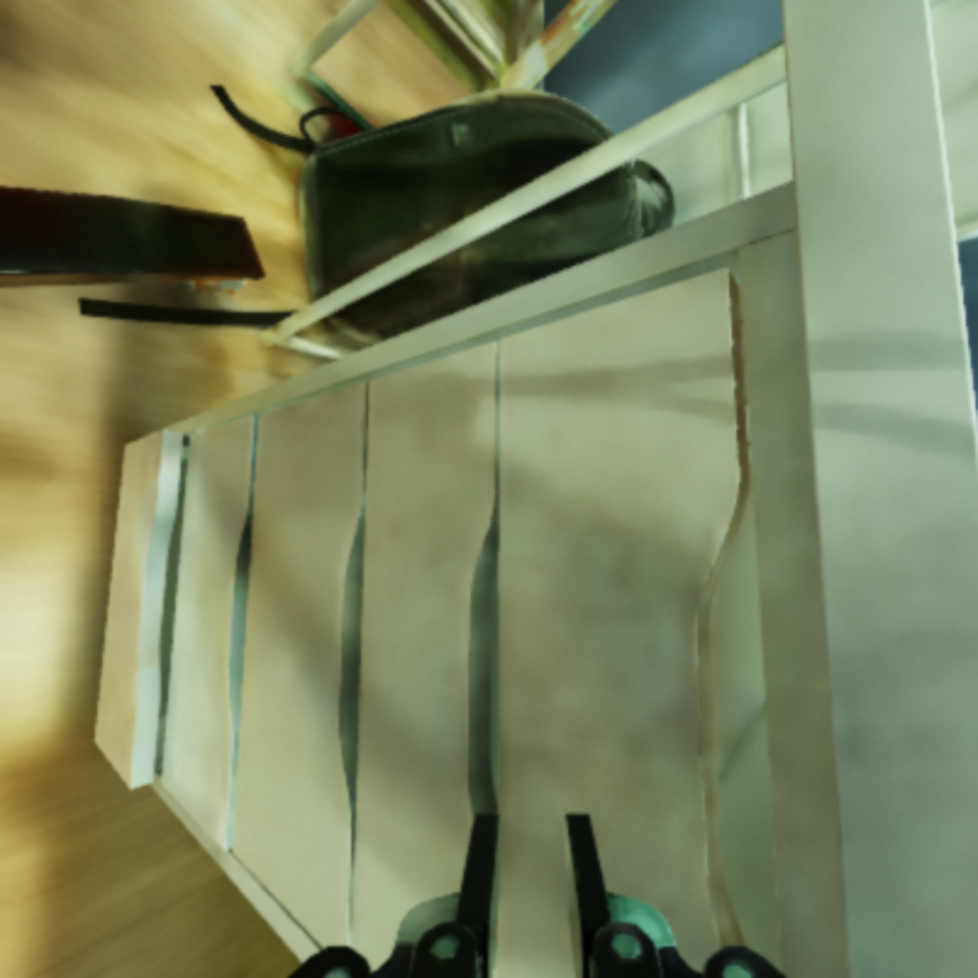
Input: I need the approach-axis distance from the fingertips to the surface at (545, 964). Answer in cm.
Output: 5.3 centimetres
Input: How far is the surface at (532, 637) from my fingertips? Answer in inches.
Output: 2.8 inches
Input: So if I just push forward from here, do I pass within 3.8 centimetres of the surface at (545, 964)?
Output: no
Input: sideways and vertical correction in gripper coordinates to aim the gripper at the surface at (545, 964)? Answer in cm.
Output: right: 0.5 centimetres, then down: 7.4 centimetres
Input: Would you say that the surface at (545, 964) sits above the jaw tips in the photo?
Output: no
